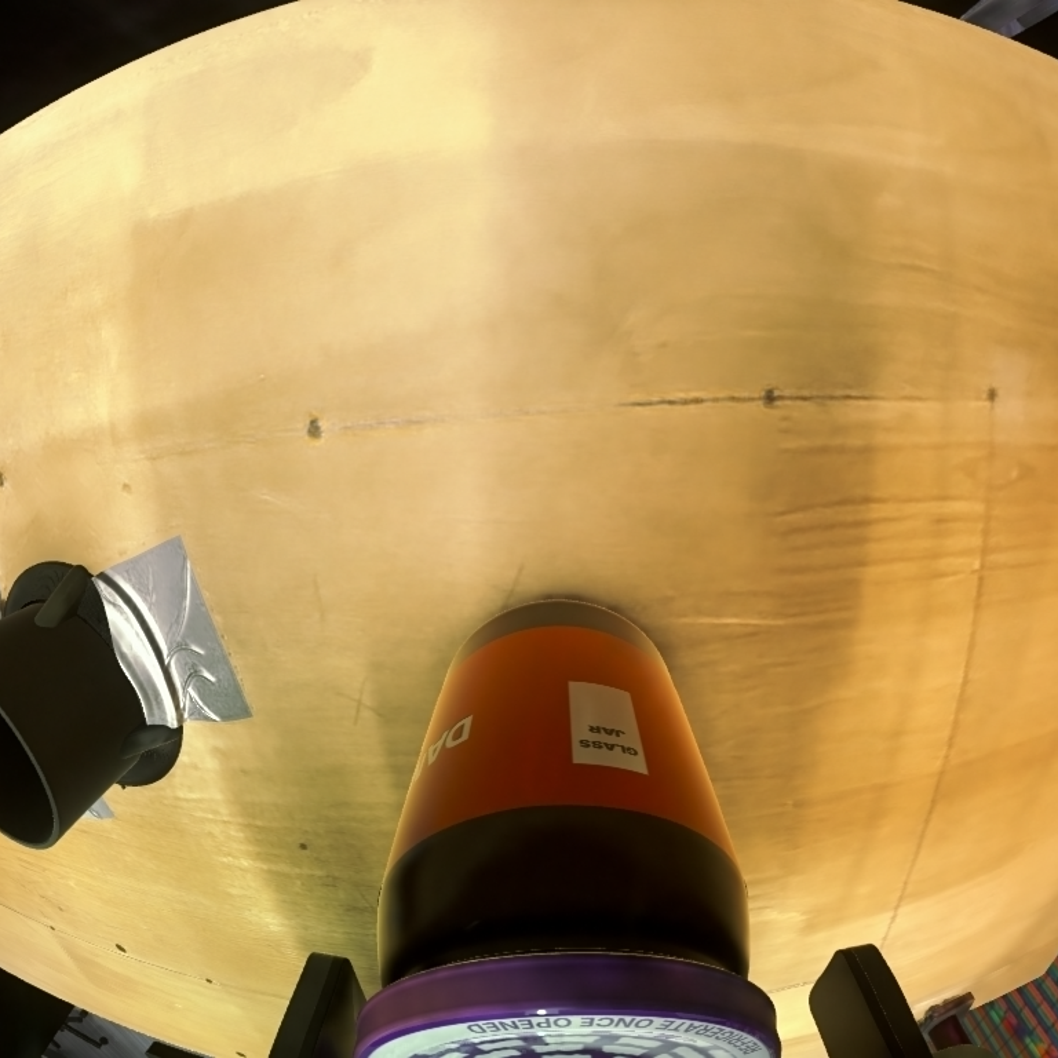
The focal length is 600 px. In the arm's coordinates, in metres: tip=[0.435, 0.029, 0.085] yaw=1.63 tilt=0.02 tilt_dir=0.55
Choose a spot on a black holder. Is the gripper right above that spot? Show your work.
Black holder: pixel (42, 689)
Where the gripper would land: (577, 699)
Offset right in the image ≈ -0.171 m
Offset up in the image ≈ 0.016 m
Image right, in the arm's axes = (cos(yaw), sin(yaw)) = (cos(1.63), sin(1.63)) = (-0.059, 0.998)
Image up, in the arm's axes = (-sin(yaw), cos(yaw)) = (-0.998, -0.059)
Move = offset right · image right + offset up · image up = -0.171 · (-0.059, 0.998) + 0.016 · (-0.998, -0.059) = (-0.006, -0.172) m
New position = tip + move = (0.435, 0.029) + (-0.006, -0.172) = (0.429, -0.143) m
Distance to move = √((-0.006)² + (-0.172)²) = 0.172 m
Lined up (within 0.02 m)? 0.172 ≥ 0.02, so no
